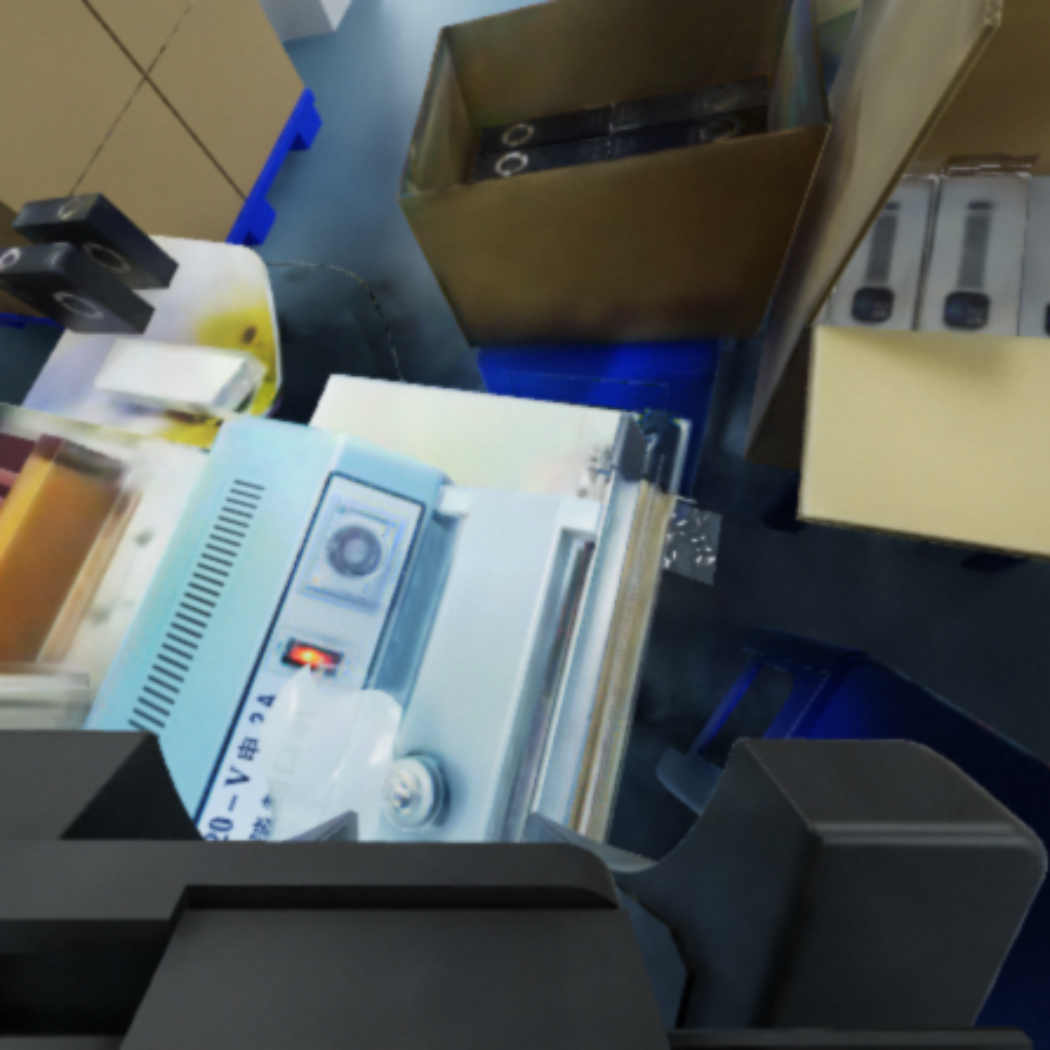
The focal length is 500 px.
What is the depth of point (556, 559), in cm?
26.2
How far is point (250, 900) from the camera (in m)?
0.03
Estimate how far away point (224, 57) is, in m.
1.43
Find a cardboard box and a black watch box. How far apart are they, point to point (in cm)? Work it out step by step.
Cardboard box: at (676, 224), depth ≈ 43.9 cm
Black watch box: at (97, 309), depth ≈ 68.4 cm
Gap in the image plane ≈ 68.5 cm
Depth gap = 68.4 - 43.9 = 24.5 cm
Straight-line distance = √(gap in the image plane² + depth gap²) = √(68.5² + 24.5²) = 72.7 cm
